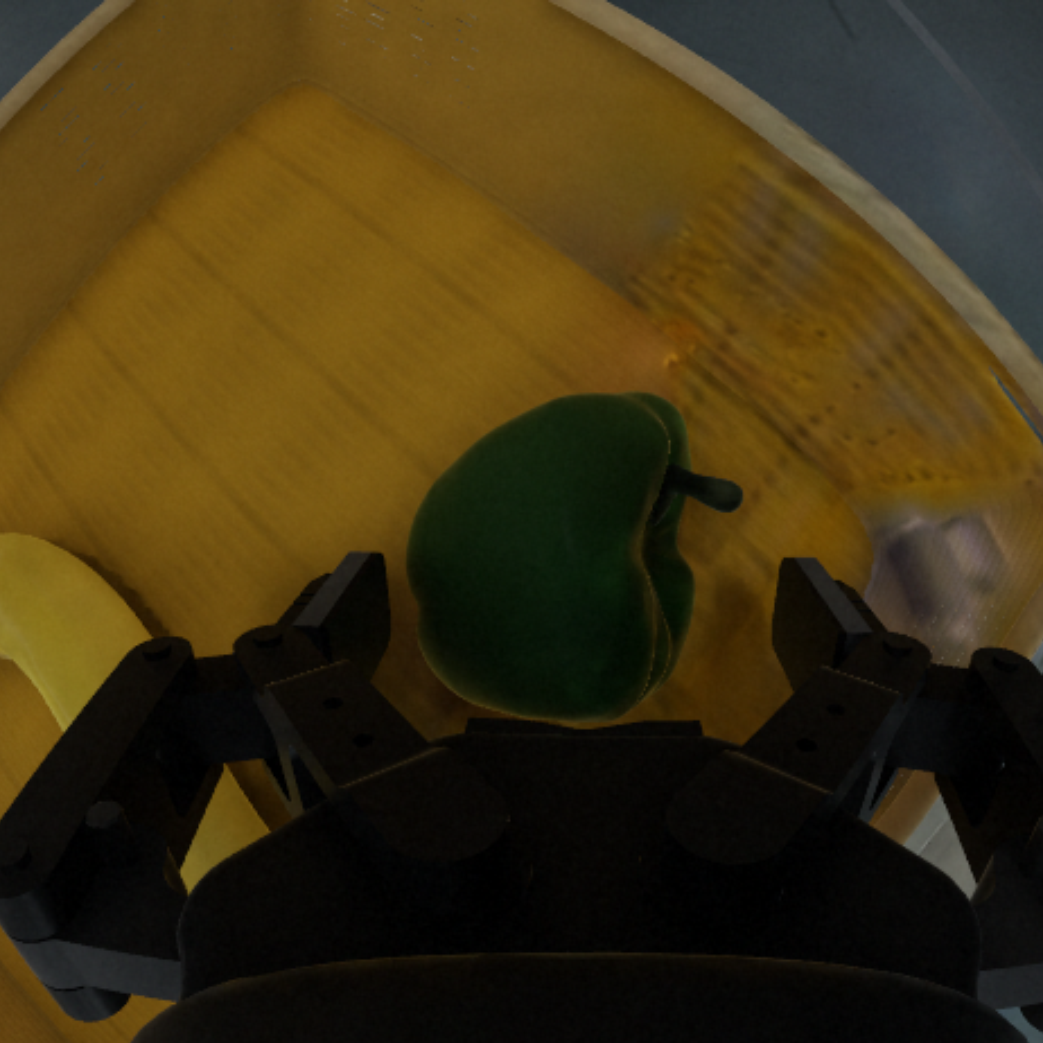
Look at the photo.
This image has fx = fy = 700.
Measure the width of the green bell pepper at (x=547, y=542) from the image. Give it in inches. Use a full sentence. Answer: The width of the green bell pepper at (x=547, y=542) is 2.5 inches.
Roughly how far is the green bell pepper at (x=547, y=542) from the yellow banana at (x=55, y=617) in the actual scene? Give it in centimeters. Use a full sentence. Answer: The vector from the green bell pepper at (x=547, y=542) to the yellow banana at (x=55, y=617) has a length of 13.6 centimeters.
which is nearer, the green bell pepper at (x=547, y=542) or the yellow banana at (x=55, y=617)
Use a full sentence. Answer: Of the yellow banana at (x=55, y=617) and the green bell pepper at (x=547, y=542), the one nearer the lens is the green bell pepper.
